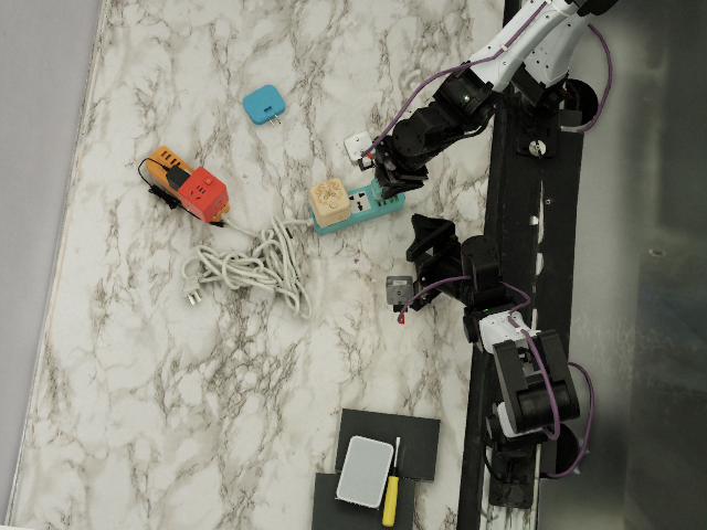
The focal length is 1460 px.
Give an estimate of the distance between the blue plug adapter at (262, 101) and the red cube socket at (212, 193). (in m) Just the number. -> 0.2
Need depth of the blue plug adapter at (262, 101) from the camera. (in m) Just the number. -> 2.5
Camera distance of the coiled white cable at (232, 277), in m? Just the number. -> 2.4
Could you work out the distance between the point at (372, 179) and the coiled white cable at (232, 277), in m? Just the number. -> 0.3
Let me know the depth of the point at (372, 179). (in m) Just the number. -> 2.4
What's the z-distance of the red cube socket at (212, 193) from the camera, in m? Just the number. -> 2.4
